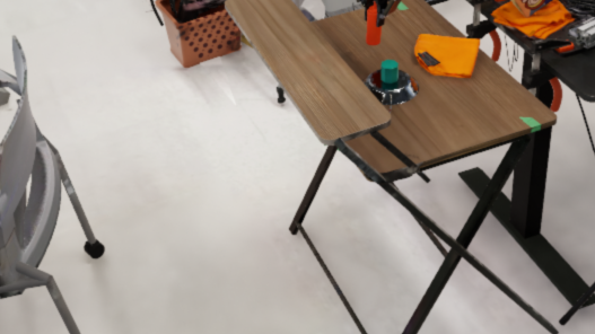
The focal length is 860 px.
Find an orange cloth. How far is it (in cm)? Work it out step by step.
Location: (553, 9)
Endpoints: (497, 22), (571, 16)
Apparent size = sqrt((571 - 497)^2 + (22 - 16)^2) = 74 px
Physical size ≈ 17.0 cm
Depth = focal length * physical size / apparent size = 860 * 17.0 / 74 = 197.6 cm
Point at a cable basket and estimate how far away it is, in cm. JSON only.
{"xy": [217, 34], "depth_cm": 337.1}
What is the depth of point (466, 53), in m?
2.03
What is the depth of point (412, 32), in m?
2.17
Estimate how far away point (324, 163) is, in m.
2.49
